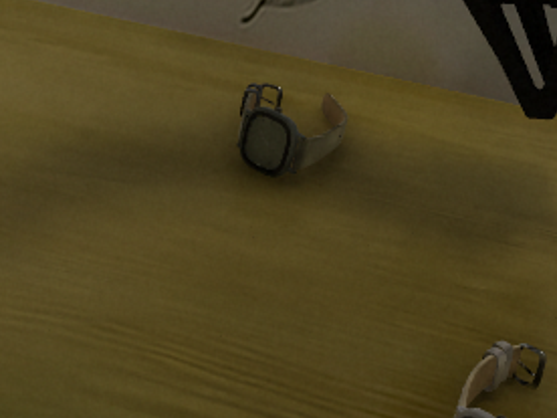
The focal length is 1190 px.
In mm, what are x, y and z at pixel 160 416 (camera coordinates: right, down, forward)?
(-41, 74, 436)

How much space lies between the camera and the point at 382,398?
0.456 m

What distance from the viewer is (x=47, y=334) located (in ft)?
1.561

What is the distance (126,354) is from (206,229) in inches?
4.28

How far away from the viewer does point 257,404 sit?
44.6cm

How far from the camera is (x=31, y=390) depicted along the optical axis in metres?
0.443

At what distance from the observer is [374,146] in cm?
67.0

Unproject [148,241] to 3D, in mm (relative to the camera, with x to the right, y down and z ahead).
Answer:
(-58, 14, 548)

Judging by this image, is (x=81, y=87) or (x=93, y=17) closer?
(x=81, y=87)

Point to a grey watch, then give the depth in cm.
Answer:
(275, 152), 61.3 cm

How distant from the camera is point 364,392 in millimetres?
459

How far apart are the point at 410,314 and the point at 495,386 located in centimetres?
6.4

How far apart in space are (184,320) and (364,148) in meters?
0.208

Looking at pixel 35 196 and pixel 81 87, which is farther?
pixel 81 87

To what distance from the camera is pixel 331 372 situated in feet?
1.538

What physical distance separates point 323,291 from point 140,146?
6.42 inches

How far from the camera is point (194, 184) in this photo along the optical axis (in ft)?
1.982
